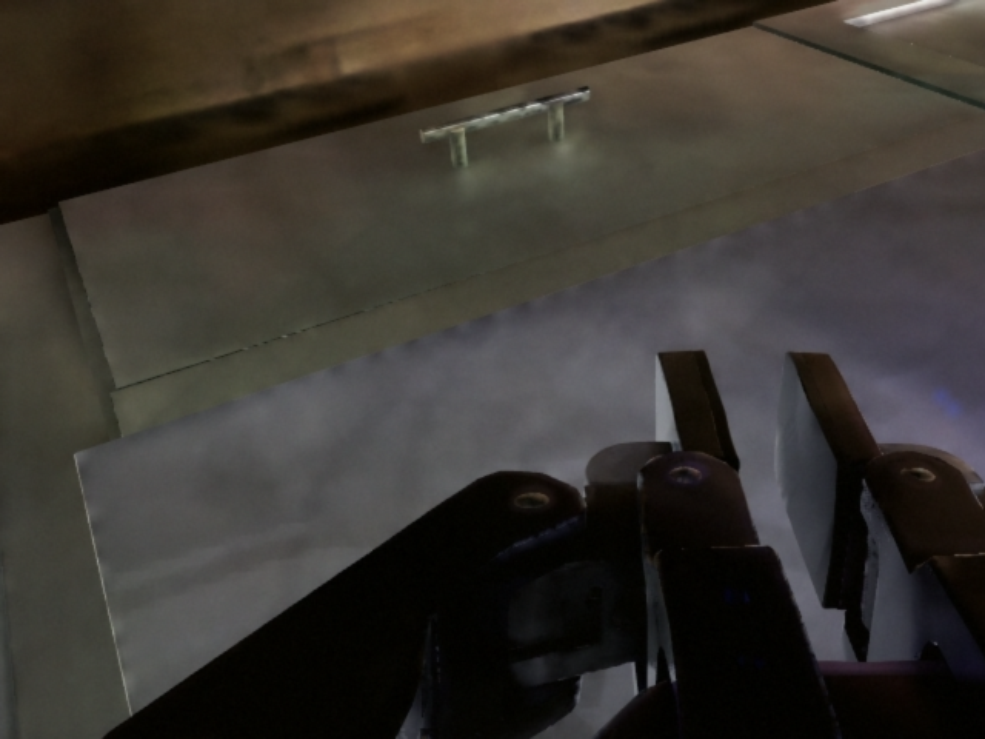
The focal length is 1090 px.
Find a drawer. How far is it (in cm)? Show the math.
Position in the image: (480, 170)
Opposite edges: (88, 296), (847, 61)
Size in pixels = sqrt((847 - 88)^2 + (296 - 61)^2) = 795 px
Actual size ≈ 58.7 cm
Depth = focal length * actual size / size in pixels = 1090 * 58.7 / 795 = 80.5 cm
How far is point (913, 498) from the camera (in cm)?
12.3
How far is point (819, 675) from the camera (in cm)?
8.8
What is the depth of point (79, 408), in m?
0.550
